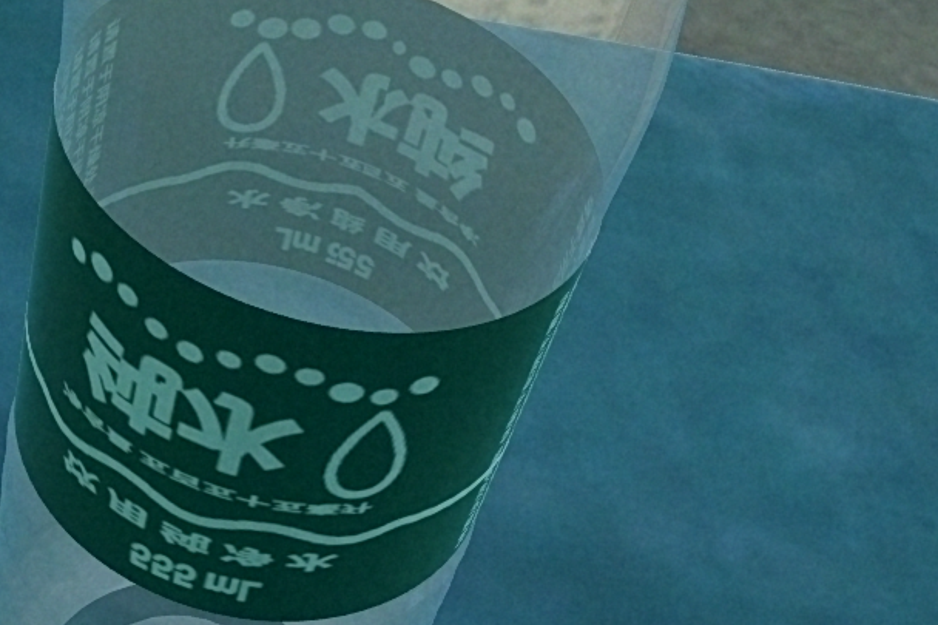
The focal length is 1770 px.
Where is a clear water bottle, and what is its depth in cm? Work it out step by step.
Position in the image: (327, 389)
Edge pixels: (30, 275), (552, 341)
Size in pixels = √((552 − 30)² + (341 − 275)²) = 526 px
Physical size ≈ 5.9 cm
Distance from the camera = focal length × physical size ÷ size in pixels = 1770 × 5.9 ÷ 526 = 19.9 cm
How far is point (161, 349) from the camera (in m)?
0.185
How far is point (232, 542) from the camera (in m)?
0.203
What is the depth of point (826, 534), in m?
0.344
